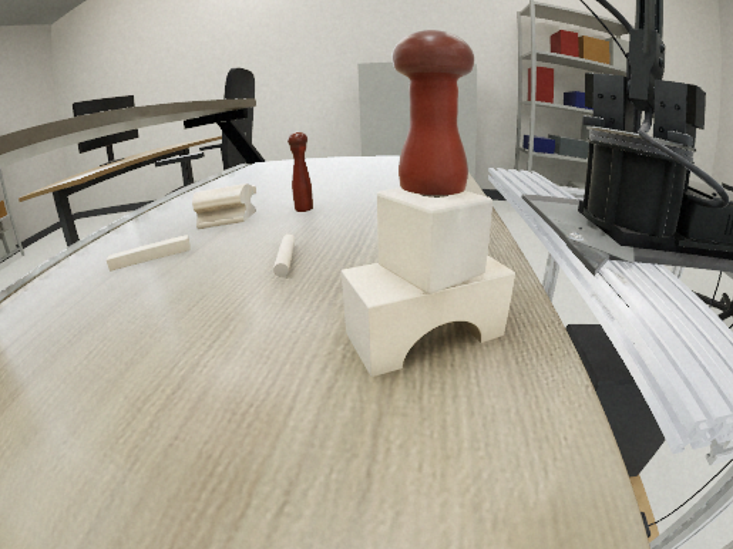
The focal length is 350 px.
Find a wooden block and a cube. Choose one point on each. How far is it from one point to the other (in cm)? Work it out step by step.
Wooden block: at (393, 313), depth ≈ 11.3 cm
Cube: at (424, 232), depth ≈ 10.4 cm
Offset across the image ≈ 2.6 cm
Depth offset = 11.3 − 10.4 = 0.9 cm
Straight-line distance = √(offset across the image² + depth offset²) = √(2.6² + 0.9²) = 2.8 cm
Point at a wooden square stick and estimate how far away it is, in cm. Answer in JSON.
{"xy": [154, 248], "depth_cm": 22.9}
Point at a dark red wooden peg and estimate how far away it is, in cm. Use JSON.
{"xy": [434, 80], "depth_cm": 9.6}
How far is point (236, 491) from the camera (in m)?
0.082
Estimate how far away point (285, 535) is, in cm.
7.2
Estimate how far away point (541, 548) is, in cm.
6.3
